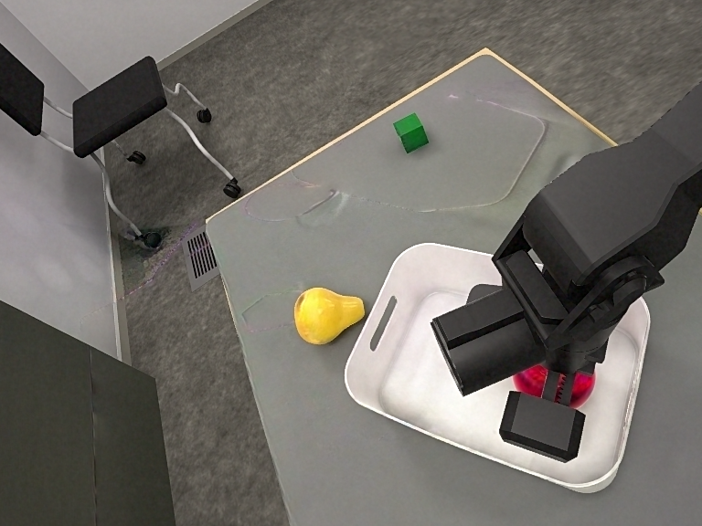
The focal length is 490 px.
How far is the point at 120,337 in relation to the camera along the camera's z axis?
1.984 m

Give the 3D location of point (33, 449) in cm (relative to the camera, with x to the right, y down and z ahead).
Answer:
(-74.1, 43.8, 122.2)

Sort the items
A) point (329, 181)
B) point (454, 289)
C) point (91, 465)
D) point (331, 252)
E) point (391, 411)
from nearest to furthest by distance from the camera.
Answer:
point (391, 411) < point (454, 289) < point (331, 252) < point (329, 181) < point (91, 465)

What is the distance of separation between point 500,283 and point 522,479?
21.6cm

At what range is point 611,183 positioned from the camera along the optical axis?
9.98 inches

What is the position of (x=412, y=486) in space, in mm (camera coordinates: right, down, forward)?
(69, 245, 537)

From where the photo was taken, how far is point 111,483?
4.499 ft

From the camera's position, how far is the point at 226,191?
223.1 cm

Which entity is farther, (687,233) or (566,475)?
(566,475)

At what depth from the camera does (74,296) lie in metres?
1.891

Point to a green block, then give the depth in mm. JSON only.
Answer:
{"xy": [406, 132], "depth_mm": 801}

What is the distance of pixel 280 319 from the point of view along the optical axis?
0.745 metres

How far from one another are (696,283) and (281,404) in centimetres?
52.6

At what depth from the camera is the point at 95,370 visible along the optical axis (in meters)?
1.587

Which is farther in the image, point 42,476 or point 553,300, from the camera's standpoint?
point 42,476

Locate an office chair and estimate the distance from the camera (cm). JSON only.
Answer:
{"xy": [137, 110], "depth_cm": 202.0}

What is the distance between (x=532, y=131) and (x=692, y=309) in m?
0.360

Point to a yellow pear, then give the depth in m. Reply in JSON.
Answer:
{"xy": [313, 327], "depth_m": 0.635}

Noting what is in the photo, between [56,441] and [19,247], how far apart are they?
2.628 ft

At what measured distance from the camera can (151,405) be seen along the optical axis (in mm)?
1738
